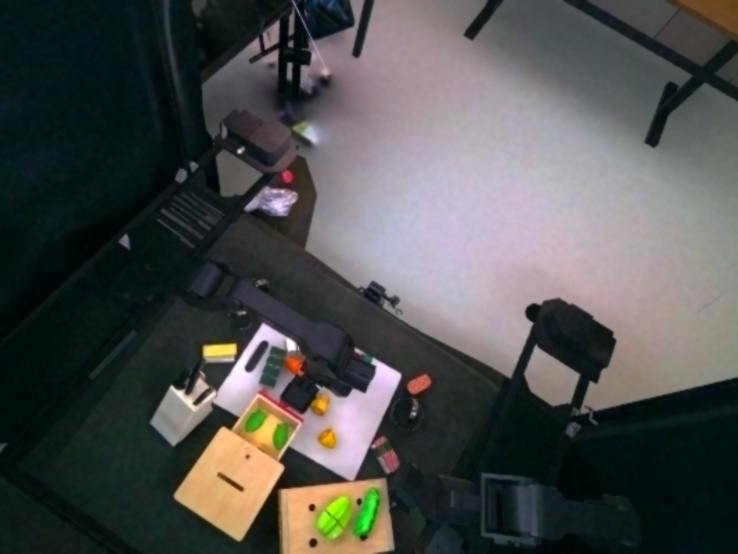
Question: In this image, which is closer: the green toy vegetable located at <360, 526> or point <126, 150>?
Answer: green toy vegetable located at <360, 526>

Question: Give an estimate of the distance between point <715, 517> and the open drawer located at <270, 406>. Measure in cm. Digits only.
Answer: 79.1

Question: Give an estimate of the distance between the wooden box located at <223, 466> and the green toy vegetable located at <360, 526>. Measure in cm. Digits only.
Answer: 28.3

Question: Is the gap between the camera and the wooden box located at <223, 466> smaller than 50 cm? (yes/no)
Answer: No.

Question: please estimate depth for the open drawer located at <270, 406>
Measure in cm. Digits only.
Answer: 98.7

